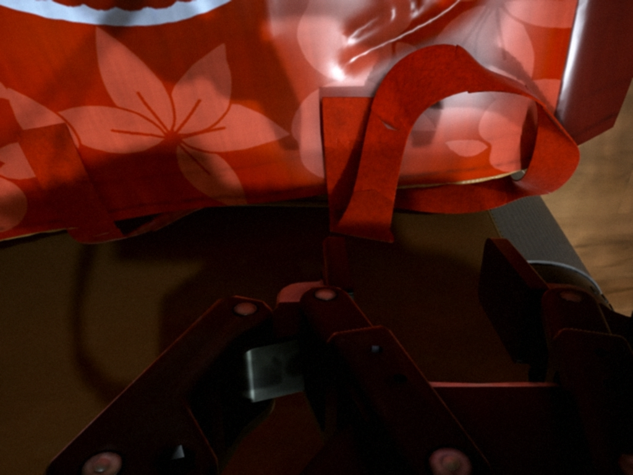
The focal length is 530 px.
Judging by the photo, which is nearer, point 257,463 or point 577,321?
point 577,321

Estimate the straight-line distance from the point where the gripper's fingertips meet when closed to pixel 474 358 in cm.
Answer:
7.3

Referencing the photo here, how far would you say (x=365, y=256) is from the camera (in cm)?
27.4

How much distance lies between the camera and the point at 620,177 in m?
0.841

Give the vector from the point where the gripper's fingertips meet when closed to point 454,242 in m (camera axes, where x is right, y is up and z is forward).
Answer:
(0.042, 0.006, 0.109)

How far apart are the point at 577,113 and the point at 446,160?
50mm

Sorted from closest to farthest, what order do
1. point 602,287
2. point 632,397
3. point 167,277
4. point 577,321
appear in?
point 632,397, point 577,321, point 167,277, point 602,287

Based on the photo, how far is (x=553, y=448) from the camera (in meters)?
0.081

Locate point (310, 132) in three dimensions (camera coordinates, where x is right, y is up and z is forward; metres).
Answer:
(-0.002, 0.039, 0.198)

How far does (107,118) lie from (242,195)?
5.7cm

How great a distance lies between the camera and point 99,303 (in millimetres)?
254

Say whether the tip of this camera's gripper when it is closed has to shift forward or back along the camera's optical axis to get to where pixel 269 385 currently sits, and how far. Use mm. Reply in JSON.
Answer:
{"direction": "back", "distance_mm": 51}

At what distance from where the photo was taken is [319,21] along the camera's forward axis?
0.172 metres

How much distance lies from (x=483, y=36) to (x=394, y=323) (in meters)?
0.123

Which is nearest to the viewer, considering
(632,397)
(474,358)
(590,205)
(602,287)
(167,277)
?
(632,397)

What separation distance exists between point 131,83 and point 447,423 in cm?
15.6

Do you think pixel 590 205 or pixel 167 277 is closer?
pixel 167 277

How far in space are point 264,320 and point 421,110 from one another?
92mm

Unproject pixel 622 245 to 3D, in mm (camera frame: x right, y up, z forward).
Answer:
(535, -15, 929)

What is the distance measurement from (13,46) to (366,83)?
11.6 centimetres

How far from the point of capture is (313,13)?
17.0 cm

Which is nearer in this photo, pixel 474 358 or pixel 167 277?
pixel 474 358

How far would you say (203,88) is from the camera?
18.5cm

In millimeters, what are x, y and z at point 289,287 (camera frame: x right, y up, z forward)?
(-7, -13, 137)

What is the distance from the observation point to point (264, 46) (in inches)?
6.93

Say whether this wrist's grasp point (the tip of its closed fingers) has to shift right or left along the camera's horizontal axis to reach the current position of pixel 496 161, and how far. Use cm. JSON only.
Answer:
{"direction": "right", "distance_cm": 4.0}

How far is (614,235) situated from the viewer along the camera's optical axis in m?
0.915
